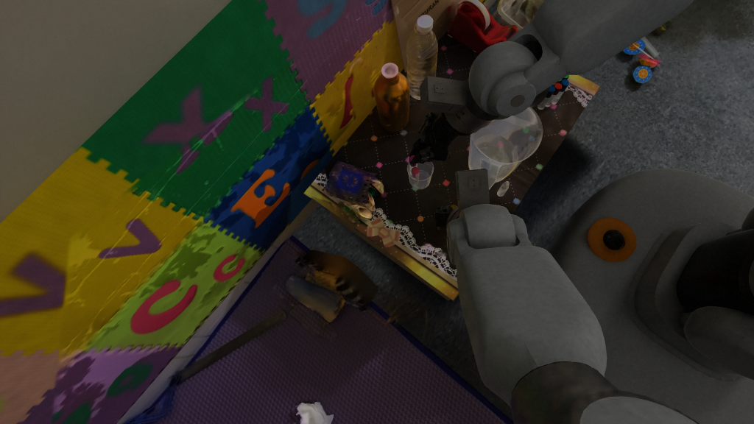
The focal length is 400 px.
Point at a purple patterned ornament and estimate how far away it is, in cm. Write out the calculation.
Pixel: (344, 188)
Edge pixels: (328, 180), (374, 202)
Size in the image = √((374 − 328)² + (202 − 180)²) = 51 px
Actual size ≈ 11.3 cm
Depth = focal length × actual size ÷ size in the image = 400 × 11.3 ÷ 51 = 88.6 cm
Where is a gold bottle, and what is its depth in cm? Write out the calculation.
Pixel: (397, 92)
Edge pixels: (376, 104), (409, 99)
Size in the image = √((409 − 376)² + (104 − 99)²) = 33 px
Actual size ≈ 7.1 cm
Depth = focal length × actual size ÷ size in the image = 400 × 7.1 ÷ 33 = 86.1 cm
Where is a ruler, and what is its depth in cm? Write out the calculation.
Pixel: (247, 335)
Edge pixels: (176, 378), (284, 313)
Size in the image = √((284 − 176)² + (378 − 313)²) = 126 px
Actual size ≈ 33.0 cm
Depth = focal length × actual size ÷ size in the image = 400 × 33.0 ÷ 126 = 104.8 cm
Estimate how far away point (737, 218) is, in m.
0.82
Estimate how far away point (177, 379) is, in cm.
107.1
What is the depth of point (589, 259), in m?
0.83
